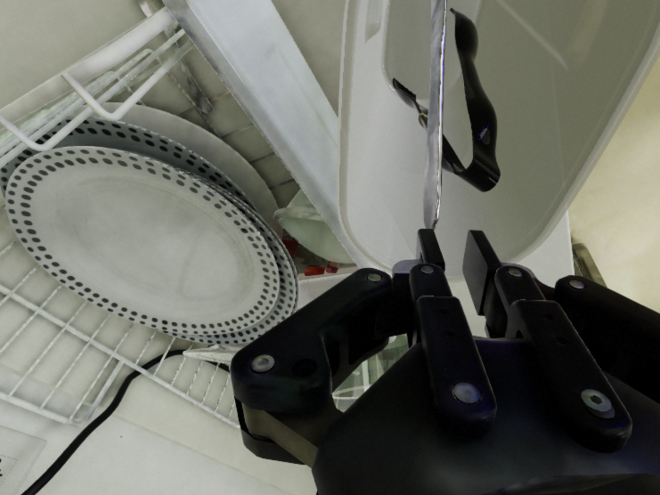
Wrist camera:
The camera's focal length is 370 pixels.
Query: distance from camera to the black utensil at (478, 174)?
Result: 0.192 m
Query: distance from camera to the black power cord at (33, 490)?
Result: 0.397 m
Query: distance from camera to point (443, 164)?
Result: 0.218 m
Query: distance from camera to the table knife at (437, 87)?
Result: 0.212 m
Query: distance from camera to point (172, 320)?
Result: 0.495 m
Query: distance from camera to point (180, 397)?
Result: 0.639 m
